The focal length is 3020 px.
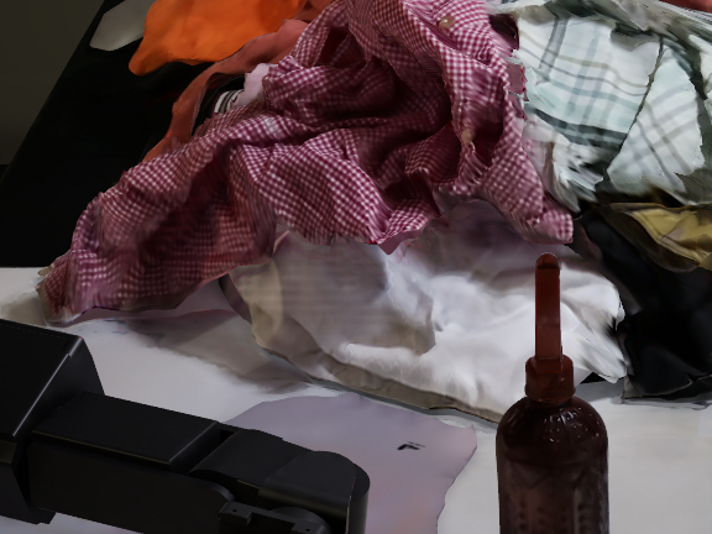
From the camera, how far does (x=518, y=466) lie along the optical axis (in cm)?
188.9

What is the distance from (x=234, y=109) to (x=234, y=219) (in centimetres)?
8.7

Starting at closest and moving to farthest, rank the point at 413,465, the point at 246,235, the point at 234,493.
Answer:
1. the point at 234,493
2. the point at 413,465
3. the point at 246,235

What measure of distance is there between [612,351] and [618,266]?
6.2cm

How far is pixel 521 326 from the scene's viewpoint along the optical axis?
2.175m

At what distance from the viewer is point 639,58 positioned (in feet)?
7.149

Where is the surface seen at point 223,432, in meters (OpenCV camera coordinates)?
(-0.083, 0.103, 1.883)

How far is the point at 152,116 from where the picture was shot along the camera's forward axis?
2.689 meters

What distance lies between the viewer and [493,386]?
2154mm

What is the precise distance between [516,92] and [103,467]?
0.451m

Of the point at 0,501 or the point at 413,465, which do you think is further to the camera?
the point at 413,465

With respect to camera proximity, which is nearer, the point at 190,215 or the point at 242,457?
the point at 242,457

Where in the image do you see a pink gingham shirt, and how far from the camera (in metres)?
(385, 108), 2.229 metres

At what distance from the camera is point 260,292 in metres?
2.289

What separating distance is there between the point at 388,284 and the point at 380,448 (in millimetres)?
129

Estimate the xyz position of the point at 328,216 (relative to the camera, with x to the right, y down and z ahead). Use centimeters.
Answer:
(-2.0, -3.6, 216.7)

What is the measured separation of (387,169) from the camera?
217.9 cm

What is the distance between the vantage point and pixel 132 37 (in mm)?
2861
